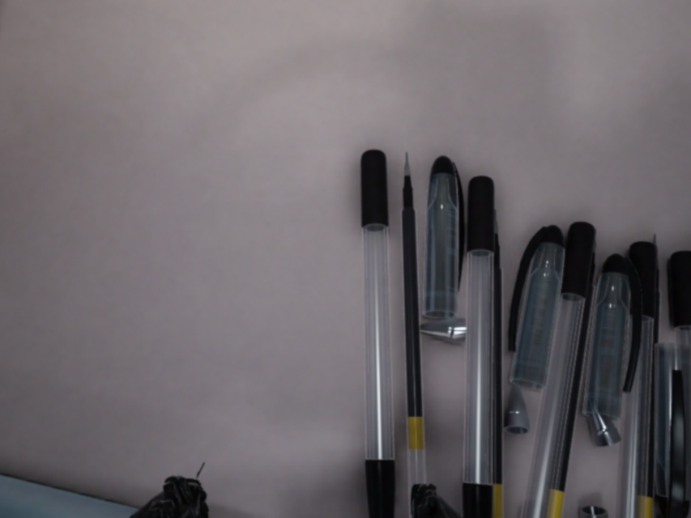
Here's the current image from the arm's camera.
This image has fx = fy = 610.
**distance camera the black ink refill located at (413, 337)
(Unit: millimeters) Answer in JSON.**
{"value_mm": 204}

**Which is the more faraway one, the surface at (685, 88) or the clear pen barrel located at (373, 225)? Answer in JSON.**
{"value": "surface at (685, 88)"}

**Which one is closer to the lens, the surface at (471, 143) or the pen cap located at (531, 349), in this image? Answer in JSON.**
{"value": "pen cap located at (531, 349)"}

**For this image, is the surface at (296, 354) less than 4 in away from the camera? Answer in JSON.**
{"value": false}

